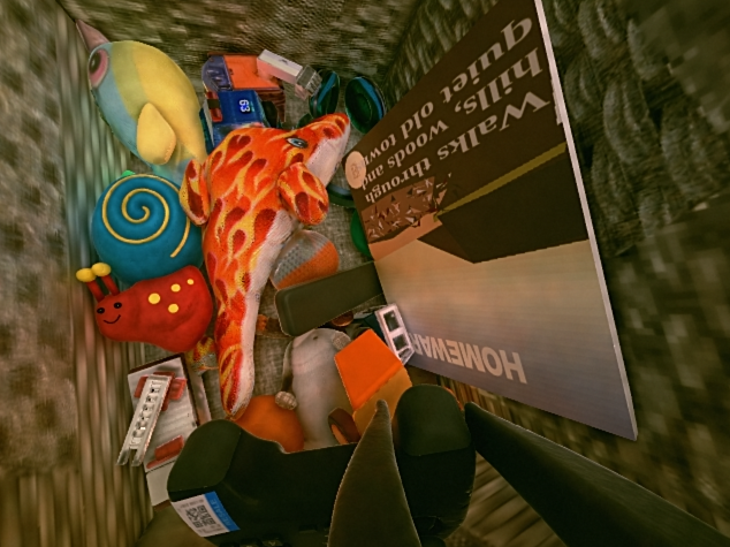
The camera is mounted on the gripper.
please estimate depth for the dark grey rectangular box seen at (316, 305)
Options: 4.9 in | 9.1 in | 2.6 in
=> 9.1 in
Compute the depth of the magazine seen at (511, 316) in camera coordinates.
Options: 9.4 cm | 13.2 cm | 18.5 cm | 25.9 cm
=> 18.5 cm
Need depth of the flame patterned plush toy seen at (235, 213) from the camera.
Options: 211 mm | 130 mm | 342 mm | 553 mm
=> 211 mm
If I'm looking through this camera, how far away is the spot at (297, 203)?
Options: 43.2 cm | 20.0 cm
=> 20.0 cm
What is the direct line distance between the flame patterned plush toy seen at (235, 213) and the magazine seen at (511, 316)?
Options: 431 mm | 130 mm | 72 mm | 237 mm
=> 237 mm
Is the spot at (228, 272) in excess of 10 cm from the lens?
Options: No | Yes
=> Yes
